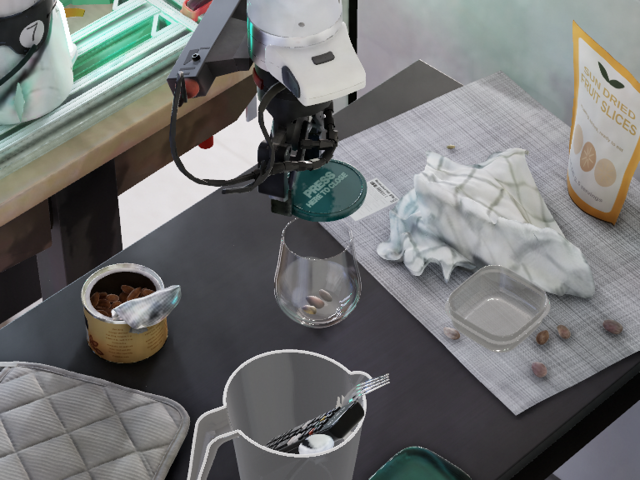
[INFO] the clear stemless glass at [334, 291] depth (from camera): 2.05 m
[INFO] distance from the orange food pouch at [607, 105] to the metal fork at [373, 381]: 0.47 m
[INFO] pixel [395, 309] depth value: 2.13 m
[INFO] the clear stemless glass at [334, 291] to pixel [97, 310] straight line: 0.24 m
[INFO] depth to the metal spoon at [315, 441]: 1.81 m
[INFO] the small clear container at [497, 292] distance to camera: 2.14 m
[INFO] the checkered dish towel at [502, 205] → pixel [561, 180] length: 0.14 m
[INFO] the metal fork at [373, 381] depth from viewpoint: 1.88 m
